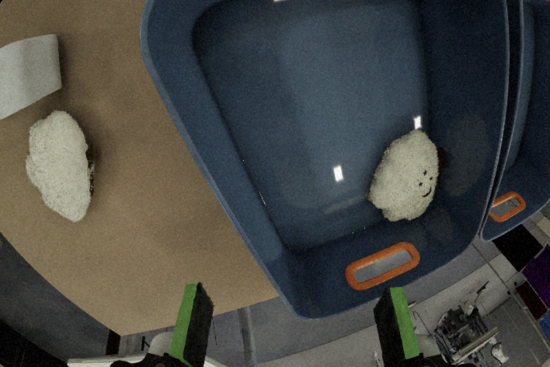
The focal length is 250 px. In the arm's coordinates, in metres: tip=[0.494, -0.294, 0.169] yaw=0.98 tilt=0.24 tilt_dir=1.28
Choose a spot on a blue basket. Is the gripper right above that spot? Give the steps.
Blue basket: pixel (378, 47)
Spot straight below the gripper: (265, 168)
Gap right in the image ≈ 0.092 m
Gap up in the image ≈ 0.104 m
Image right, in the arm's axes = (cos(yaw), sin(yaw)) = (cos(0.98), sin(0.98)) = (0.557, 0.830)
Image up, in the arm's axes = (-sin(yaw), cos(yaw)) = (-0.830, 0.557)
Move = gap right × image right + gap up × image up = 0.092 × (0.557, 0.830) + 0.104 × (-0.830, 0.557) = (-0.035, 0.134) m
New position = tip + move = (0.494, -0.294) + (-0.035, 0.134) = (0.459, -0.160) m
Length of the move = √((-0.035)² + 0.134²) = 0.138 m
Lined up (within 0.02 m)? 0.138 ≥ 0.02, so no
